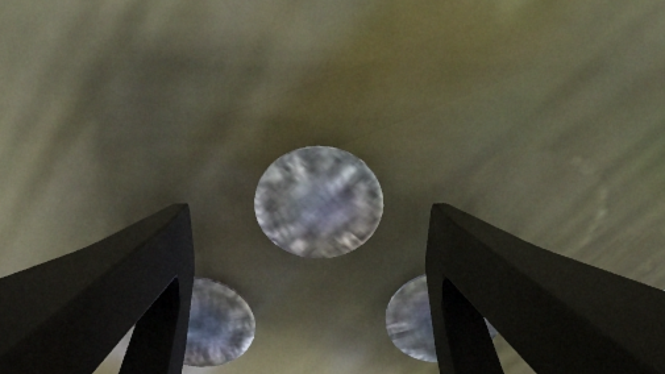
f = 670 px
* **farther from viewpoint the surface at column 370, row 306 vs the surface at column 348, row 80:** the surface at column 370, row 306
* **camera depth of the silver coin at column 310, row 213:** 13.2 centimeters
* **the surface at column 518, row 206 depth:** 13.5 centimeters
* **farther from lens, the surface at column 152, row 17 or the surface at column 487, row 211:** the surface at column 487, row 211
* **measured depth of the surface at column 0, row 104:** 12.2 centimeters
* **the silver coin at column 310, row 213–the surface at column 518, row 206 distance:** 4.1 centimeters
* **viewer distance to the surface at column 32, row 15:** 11.3 centimeters
